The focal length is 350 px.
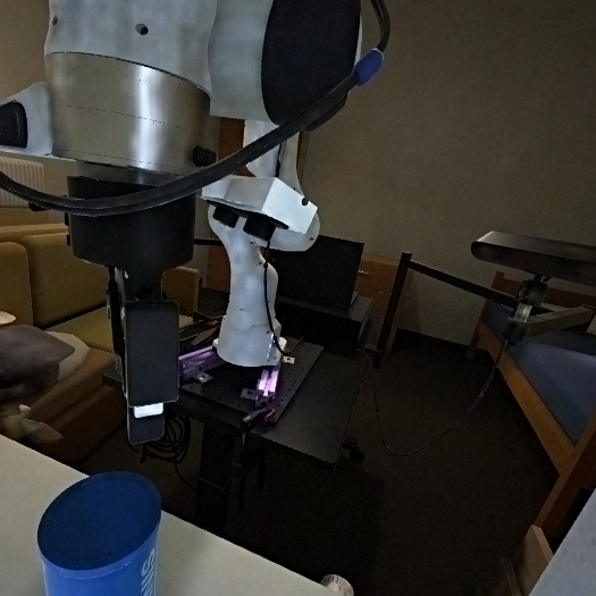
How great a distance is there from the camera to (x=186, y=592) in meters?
0.366

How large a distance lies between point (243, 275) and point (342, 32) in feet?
1.869

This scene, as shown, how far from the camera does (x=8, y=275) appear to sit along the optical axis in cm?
141.5

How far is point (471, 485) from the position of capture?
5.725 ft

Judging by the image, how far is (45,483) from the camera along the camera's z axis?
0.455 metres

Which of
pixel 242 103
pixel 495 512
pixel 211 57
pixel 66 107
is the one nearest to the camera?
pixel 66 107

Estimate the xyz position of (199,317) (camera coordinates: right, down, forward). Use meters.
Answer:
(-0.345, 0.069, 1.172)

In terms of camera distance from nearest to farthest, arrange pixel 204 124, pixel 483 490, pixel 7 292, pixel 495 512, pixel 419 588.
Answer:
pixel 204 124, pixel 419 588, pixel 7 292, pixel 495 512, pixel 483 490

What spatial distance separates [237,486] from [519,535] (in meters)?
1.225

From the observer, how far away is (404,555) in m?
1.301

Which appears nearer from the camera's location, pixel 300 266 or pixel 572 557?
pixel 572 557

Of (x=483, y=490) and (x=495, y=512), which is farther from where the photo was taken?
(x=483, y=490)

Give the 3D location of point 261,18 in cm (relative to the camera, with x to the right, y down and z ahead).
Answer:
(-2.4, -17.4, 22.5)

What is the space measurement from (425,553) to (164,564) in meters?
1.325

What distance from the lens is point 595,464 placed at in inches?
57.42

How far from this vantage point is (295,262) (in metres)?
1.299

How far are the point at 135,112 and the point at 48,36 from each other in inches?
2.20

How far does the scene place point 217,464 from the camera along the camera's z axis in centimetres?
86.3

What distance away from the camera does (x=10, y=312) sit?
1.454m

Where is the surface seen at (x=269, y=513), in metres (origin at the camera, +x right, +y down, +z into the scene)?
(-0.119, 0.874, 1.352)

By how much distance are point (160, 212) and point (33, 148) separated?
0.251ft

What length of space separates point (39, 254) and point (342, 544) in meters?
1.808

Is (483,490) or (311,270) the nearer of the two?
(311,270)
